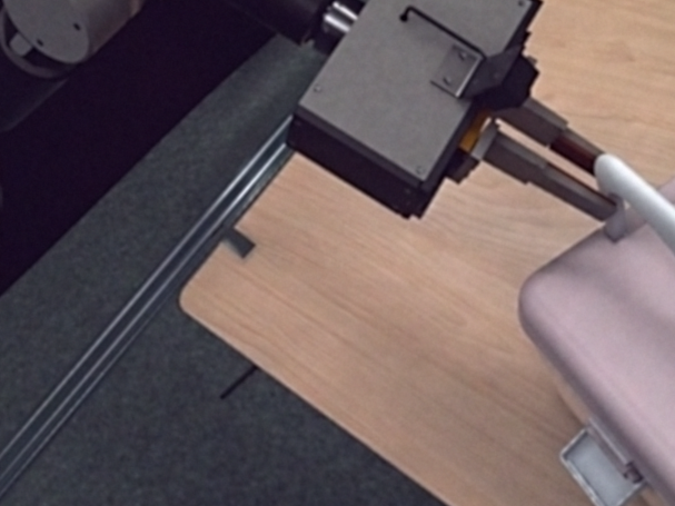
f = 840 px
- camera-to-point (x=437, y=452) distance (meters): 0.637
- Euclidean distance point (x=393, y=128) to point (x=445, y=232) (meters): 0.308
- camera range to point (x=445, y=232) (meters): 0.737
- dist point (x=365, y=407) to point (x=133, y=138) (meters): 1.375
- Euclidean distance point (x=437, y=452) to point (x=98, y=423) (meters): 1.100
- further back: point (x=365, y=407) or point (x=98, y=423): point (x=98, y=423)
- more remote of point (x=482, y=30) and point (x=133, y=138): point (x=133, y=138)
